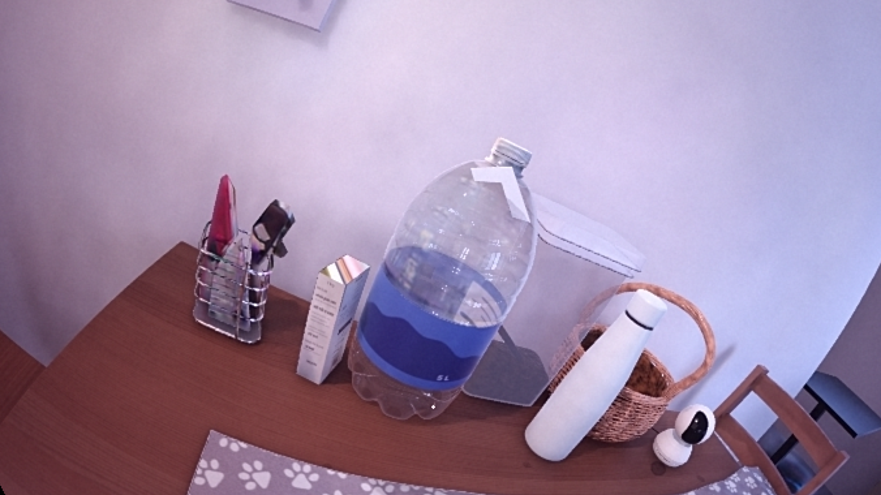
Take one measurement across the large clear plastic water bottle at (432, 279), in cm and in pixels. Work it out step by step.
Actual span ≈ 13.9 cm
Opposite edges: (383, 255), (505, 316)
Span in the image = √((505 - 383)² + (316 - 255)²) = 136 px
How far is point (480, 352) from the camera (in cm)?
39.8
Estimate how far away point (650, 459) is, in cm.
52.0
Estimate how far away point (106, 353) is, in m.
0.234
